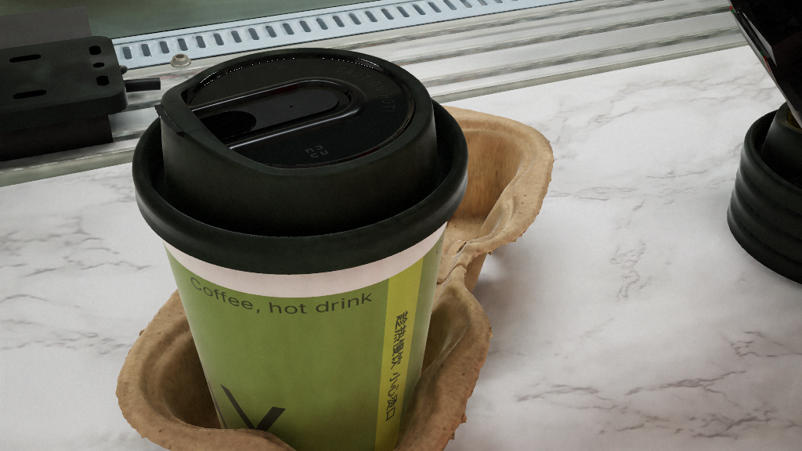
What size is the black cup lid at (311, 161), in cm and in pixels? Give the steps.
True size ~ 8.8 cm
Edge pixels: (132, 161), (468, 161)
Size in the image = 468 - 132 = 336 px
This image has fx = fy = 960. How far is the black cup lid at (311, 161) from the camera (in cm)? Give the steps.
Distance = focal length * true size / size in the image = 960 * 8.8 / 336 = 25.1 cm
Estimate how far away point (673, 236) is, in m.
0.42
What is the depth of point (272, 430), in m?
0.28
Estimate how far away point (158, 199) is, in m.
0.24
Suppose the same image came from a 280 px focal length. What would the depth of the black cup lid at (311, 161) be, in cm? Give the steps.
Distance = focal length * true size / size in the image = 280 * 8.8 / 336 = 7.3 cm
